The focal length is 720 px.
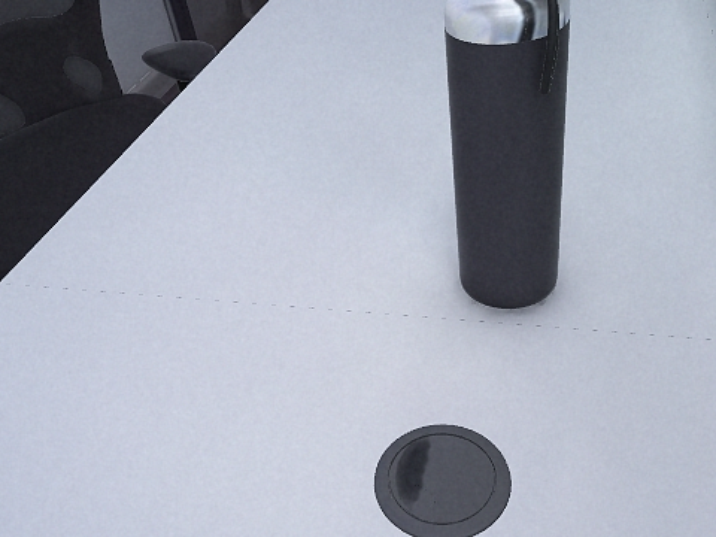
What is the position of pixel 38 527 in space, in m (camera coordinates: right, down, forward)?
(-0.185, 0.150, 0.414)

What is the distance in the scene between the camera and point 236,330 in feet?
1.72

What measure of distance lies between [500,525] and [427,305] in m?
0.18

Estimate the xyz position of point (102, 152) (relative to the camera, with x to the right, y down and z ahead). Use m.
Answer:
(-0.485, -0.219, 1.358)

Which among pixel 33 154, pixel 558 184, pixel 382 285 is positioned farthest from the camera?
pixel 33 154

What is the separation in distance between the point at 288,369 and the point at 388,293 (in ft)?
0.32

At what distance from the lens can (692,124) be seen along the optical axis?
0.66 meters

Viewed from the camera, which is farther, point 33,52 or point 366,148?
point 33,52

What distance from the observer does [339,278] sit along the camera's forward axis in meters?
0.56

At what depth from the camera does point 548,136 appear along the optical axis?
0.42 meters

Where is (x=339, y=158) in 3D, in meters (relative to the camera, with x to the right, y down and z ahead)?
(-0.018, -0.106, 0.699)

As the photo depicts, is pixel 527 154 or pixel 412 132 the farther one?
pixel 412 132

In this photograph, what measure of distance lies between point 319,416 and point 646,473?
18.9 centimetres

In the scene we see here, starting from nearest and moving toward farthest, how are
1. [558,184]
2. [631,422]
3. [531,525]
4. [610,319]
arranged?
[531,525] → [631,422] → [558,184] → [610,319]

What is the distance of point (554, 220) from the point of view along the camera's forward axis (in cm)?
46.6

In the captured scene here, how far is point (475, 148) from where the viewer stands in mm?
430

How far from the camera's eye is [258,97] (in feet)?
2.74

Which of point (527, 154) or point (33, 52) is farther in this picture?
point (33, 52)

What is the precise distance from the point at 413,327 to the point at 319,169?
0.24m

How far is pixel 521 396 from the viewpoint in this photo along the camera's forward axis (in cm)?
44.3

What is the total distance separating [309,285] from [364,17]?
57.1 cm

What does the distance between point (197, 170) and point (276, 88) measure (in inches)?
7.24

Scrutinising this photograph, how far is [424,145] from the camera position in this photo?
69.7 centimetres
